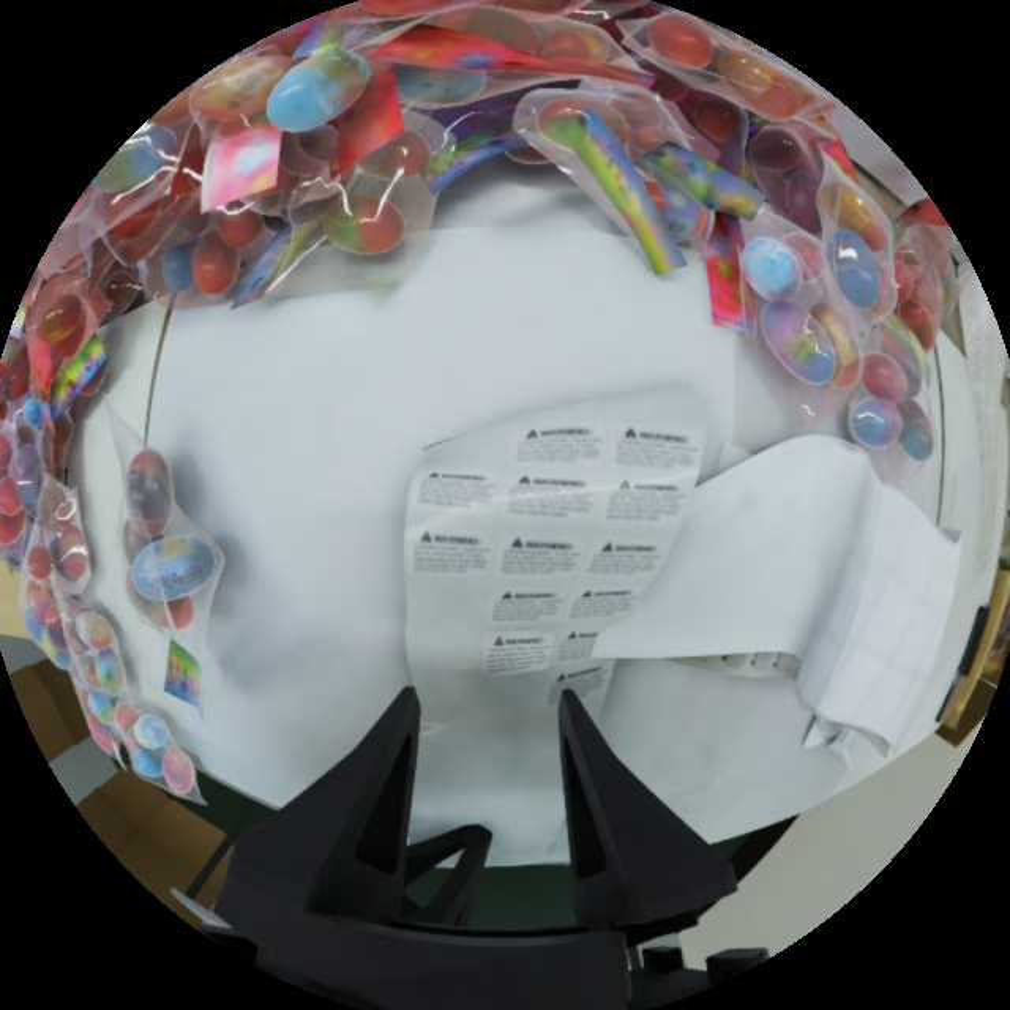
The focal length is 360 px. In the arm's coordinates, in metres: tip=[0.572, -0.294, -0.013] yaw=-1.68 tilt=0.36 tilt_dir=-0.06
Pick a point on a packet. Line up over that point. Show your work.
Packet: at (376, 115)
Where the gripper would land: (493, 655)
Offset right in the image ≈ -0.039 m
Offset up in the image ≈ 0.202 m
Image right, in the arm's axes = (cos(yaw), sin(yaw)) = (cos(-1.68), sin(-1.68)) = (-0.109, -0.994)
Image up, in the arm's axes = (-sin(yaw), cos(yaw)) = (0.994, -0.109)
Move = offset right · image right + offset up · image up = -0.039 · (-0.109, -0.994) + 0.202 · (0.994, -0.109) = (0.205, 0.017) m
Target = tip + move = (0.572, -0.294) + (0.205, 0.017) = (0.777, -0.277) m
Length of the move = √(0.205² + 0.017²) = 0.206 m
Lined up already (within 0.02 m)? 0.206 ≥ 0.02, so no
